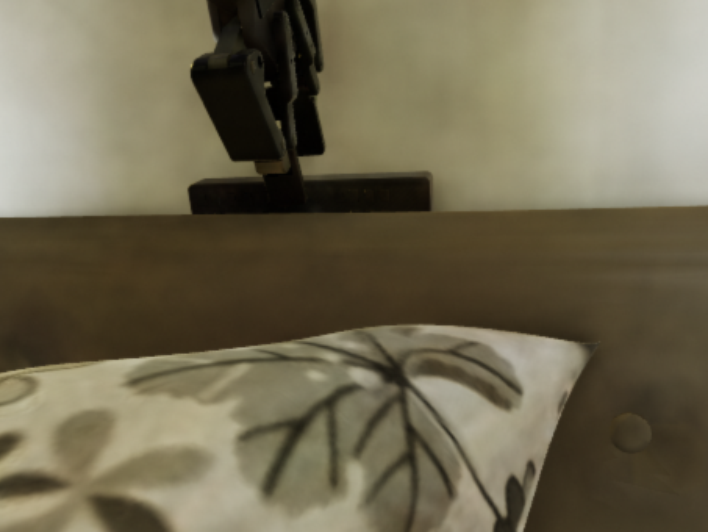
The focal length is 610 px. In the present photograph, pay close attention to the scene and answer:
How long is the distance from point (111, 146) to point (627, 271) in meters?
0.400

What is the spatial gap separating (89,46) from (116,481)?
0.430m

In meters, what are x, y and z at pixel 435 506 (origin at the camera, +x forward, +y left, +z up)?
(0.177, -0.024, -0.070)

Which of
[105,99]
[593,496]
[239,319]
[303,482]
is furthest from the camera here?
[105,99]

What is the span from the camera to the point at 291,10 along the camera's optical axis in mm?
319

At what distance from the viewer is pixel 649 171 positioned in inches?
16.09

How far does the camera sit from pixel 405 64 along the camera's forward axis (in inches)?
16.68

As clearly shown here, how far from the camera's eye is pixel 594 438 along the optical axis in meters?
0.280

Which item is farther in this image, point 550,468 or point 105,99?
point 105,99

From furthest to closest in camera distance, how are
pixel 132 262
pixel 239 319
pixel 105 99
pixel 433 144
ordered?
1. pixel 105 99
2. pixel 433 144
3. pixel 132 262
4. pixel 239 319

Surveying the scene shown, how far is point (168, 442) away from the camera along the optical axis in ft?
0.478

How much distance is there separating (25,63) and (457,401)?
466 millimetres

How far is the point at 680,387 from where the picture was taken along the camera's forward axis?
26.7 centimetres

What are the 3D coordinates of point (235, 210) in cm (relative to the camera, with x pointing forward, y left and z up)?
(39.9, 7.8, 3.6)

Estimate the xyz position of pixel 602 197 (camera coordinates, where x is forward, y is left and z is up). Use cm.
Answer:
(42.0, -17.1, 4.7)

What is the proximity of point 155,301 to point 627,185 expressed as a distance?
314mm

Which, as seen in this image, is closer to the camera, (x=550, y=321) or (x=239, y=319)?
(x=550, y=321)

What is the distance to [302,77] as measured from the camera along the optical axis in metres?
0.371

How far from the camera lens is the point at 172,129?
0.477m

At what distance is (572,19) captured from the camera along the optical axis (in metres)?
0.393

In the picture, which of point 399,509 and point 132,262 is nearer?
point 399,509

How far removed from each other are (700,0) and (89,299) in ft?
1.317

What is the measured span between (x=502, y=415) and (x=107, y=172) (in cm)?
40.9
